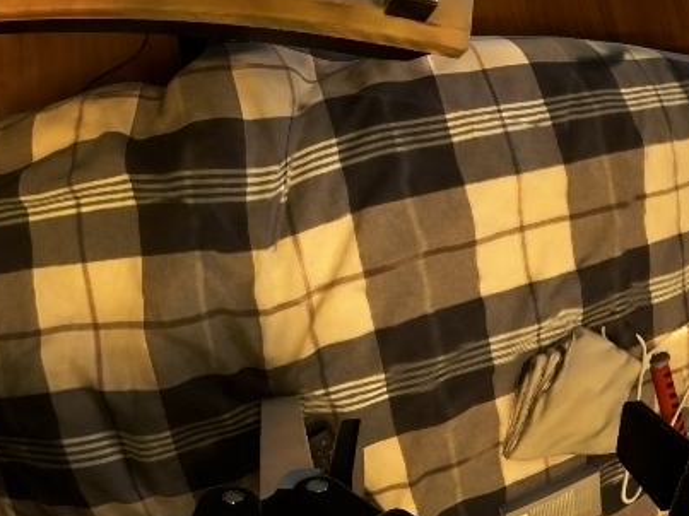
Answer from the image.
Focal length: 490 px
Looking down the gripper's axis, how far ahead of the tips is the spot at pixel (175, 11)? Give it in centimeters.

Something like 22.4 cm.

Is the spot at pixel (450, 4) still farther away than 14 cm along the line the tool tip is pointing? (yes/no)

yes

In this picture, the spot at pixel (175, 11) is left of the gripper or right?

Easy: left.

